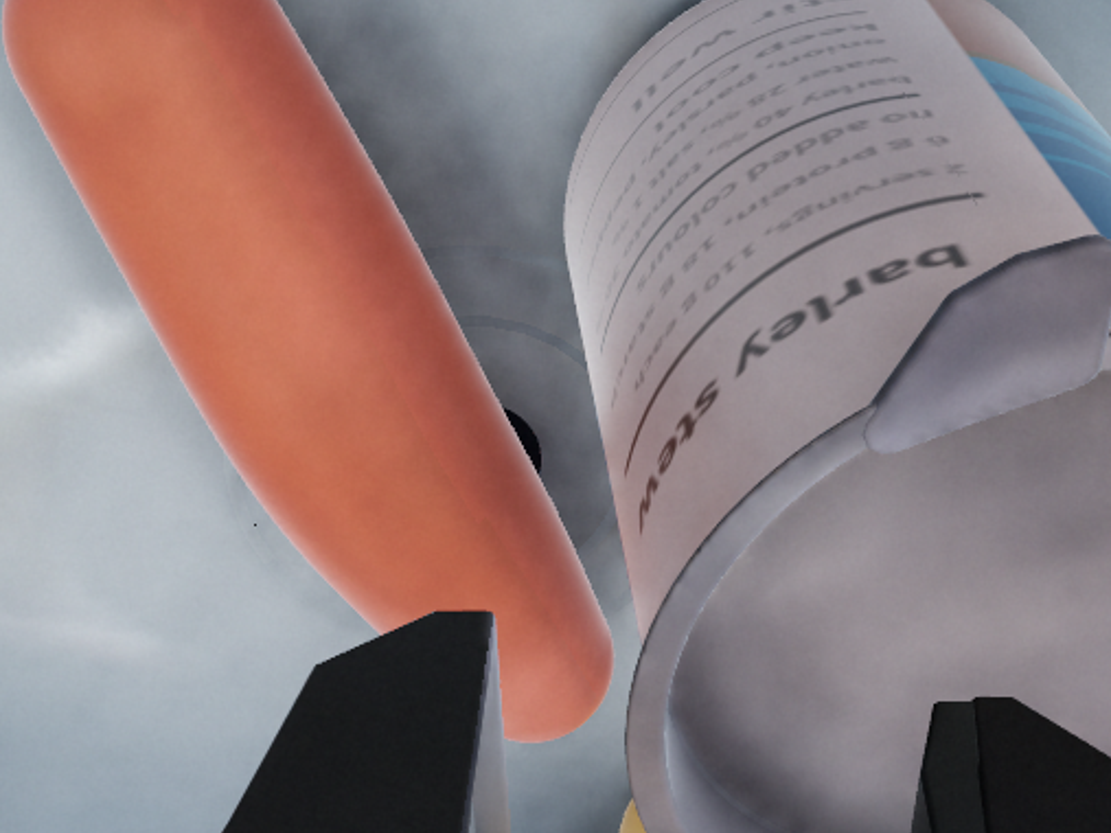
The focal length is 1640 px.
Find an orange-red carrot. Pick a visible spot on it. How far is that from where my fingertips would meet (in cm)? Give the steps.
Where the fingertips would meet: at (702, 811), depth ≈ 11.9 cm
Orange-red carrot: at (285, 213), depth ≈ 15.7 cm
Forward = object depth − fingertip depth = 15.7 − 11.9 = 3.8 cm
Right of the fingertips ≈ -3.9 cm
Down from the fingertips ≈ -4.7 cm
Distance = √(forward² + right² + down²) = √(3.8² + (-3.9)² + (-4.7)²) = 7.2 cm
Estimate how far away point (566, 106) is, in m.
0.185
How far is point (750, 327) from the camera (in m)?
0.129
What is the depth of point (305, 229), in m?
0.159
